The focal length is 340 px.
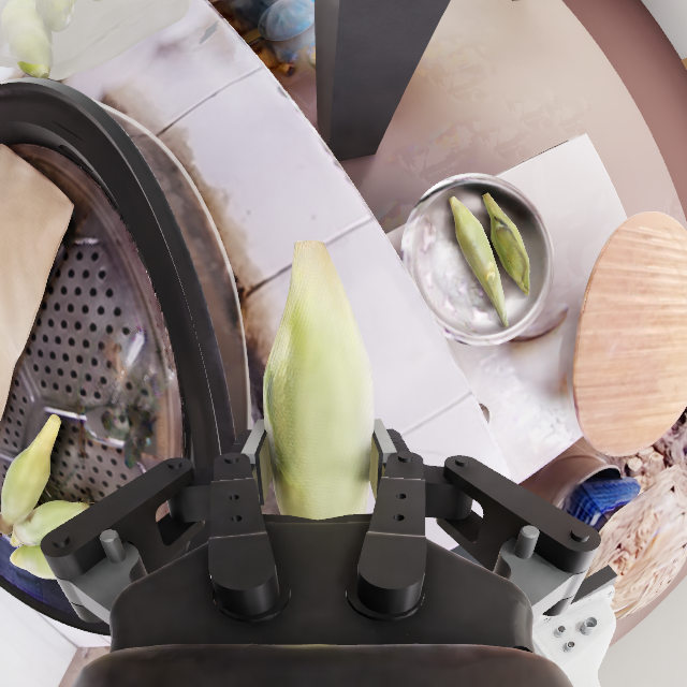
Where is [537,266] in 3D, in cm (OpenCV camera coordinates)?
(33.6, -13.3, 52.4)

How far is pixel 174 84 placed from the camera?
0.196 meters

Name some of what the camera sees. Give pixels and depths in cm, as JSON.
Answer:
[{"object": "large black wok", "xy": [146, 202], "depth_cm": 17.5}, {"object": "small green corn cob", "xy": [507, 236], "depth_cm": 48.7}]

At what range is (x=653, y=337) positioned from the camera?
44.7cm

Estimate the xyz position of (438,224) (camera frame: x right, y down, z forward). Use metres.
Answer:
(0.153, -0.191, 0.519)

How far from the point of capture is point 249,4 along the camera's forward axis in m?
0.517

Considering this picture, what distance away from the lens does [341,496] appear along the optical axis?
12.3cm

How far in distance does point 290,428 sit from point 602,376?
1.813 ft

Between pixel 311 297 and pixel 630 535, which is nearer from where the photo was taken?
pixel 311 297

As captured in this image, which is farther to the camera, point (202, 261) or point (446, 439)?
point (446, 439)

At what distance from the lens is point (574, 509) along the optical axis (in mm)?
812

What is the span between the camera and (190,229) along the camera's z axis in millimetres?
206

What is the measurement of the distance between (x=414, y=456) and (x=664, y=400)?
0.736 meters

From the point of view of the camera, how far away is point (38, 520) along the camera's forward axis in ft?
0.720

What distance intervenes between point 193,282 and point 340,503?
5.50 inches

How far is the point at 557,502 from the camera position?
88.3 centimetres

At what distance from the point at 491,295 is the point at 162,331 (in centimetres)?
47.5

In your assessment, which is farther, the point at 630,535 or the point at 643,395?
the point at 630,535
